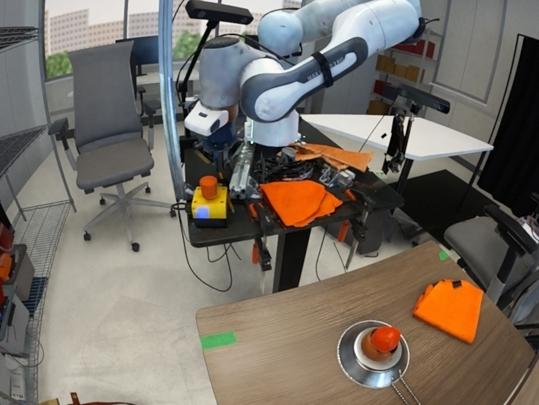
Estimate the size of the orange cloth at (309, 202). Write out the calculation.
Real size ~ 18.4 cm
Opposite edges: (269, 205), (342, 201)
Apparent size = sqrt((342 - 269)**2 + (205 - 201)**2) = 73 px
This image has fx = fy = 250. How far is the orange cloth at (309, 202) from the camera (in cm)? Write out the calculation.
Depth = focal length * real size / apparent size = 250 * 18.4 / 73 = 63.0 cm
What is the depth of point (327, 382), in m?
0.305
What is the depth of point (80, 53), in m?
0.991
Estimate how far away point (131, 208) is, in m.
1.595
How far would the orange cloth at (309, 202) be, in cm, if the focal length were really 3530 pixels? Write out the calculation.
Depth = focal length * real size / apparent size = 3530 * 18.4 / 73 = 889.8 cm
